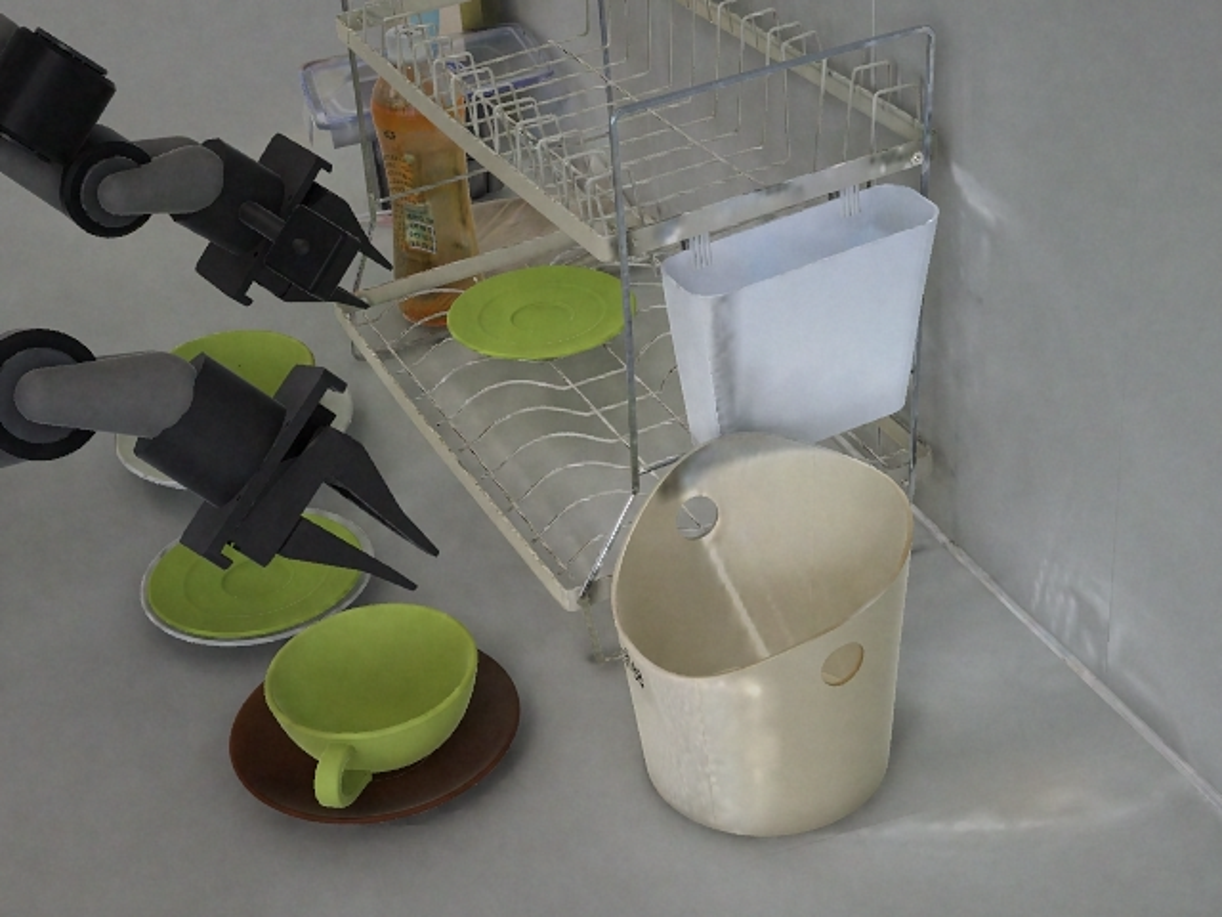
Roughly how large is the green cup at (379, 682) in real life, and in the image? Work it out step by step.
Actual size ≈ 10.9 cm
Edge pixels: (292, 738), (466, 628)
Apparent size = √((466 − 292)² + (738 − 628)²) = 206 px
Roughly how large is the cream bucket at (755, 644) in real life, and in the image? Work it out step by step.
Actual size ≈ 20.4 cm
Edge pixels: (732, 832), (775, 434)
Apparent size = √((775 − 732)² + (832 − 434)²) = 400 px
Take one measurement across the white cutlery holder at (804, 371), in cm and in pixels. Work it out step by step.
Actual size ≈ 13.4 cm
Edge pixels: (674, 344), (921, 296)
Apparent size = √((921 − 674)² + (344 − 296)²) = 252 px
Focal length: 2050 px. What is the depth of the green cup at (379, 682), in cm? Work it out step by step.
Depth = focal length × actual size / apparent size = 2050 × 10.9 / 206 = 108.5 cm
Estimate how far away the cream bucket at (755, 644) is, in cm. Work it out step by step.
Depth = focal length × actual size / apparent size = 2050 × 20.4 / 400 = 104.5 cm
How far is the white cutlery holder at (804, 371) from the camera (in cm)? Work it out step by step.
Depth = focal length × actual size / apparent size = 2050 × 13.4 / 252 = 109.0 cm
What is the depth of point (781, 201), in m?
1.051
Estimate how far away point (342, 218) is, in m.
1.265
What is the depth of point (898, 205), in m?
1.078
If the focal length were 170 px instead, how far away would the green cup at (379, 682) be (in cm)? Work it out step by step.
Depth = focal length × actual size / apparent size = 170 × 10.9 / 206 = 9.0 cm
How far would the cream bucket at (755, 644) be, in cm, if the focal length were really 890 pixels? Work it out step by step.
Depth = focal length × actual size / apparent size = 890 × 20.4 / 400 = 45.4 cm
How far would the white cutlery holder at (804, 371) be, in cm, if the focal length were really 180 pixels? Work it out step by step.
Depth = focal length × actual size / apparent size = 180 × 13.4 / 252 = 9.6 cm
